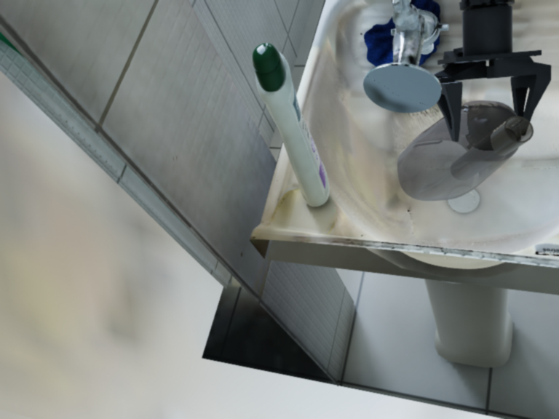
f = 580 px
<question>Estimate the distance between the camera and point (330, 91). In centimeters, please.</question>
<answer>98 cm</answer>
<question>From the camera, how far is the chrome tap @ (403, 76)? In centimeters, please.</question>
<answer>43 cm</answer>
<question>Could you check which is nearer to the camera, point (463, 298) or the translucent dust cup @ (497, 129)?</question>
<answer>The translucent dust cup @ (497, 129)</answer>
<question>How far is the white bottle @ (270, 74) from where the picture was taken? In centimeters, please.</question>
<answer>62 cm</answer>
<question>How much further from the camera does point (508, 323) appear to be than point (343, 145)? In centimeters, please.</question>
<answer>49 cm</answer>
